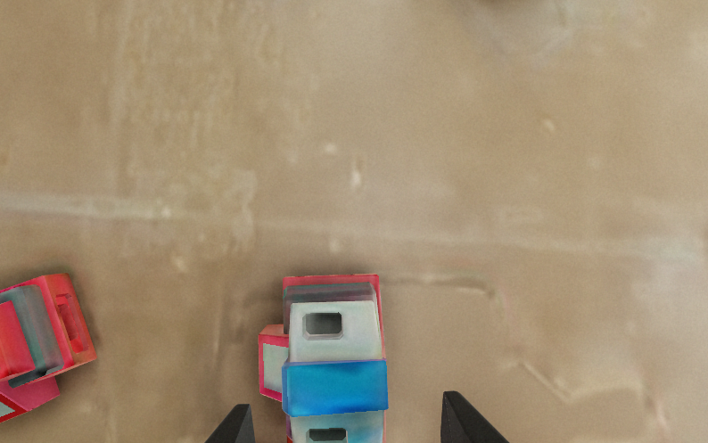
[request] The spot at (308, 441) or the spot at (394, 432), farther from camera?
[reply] The spot at (394, 432) is further.
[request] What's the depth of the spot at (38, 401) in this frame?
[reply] That's 150 millimeters.
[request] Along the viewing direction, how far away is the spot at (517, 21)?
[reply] Estimated at 176 millimeters.
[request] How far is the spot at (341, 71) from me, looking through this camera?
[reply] It's about 173 millimeters away.
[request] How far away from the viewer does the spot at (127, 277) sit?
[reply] It's roughly 165 millimeters from the lens.
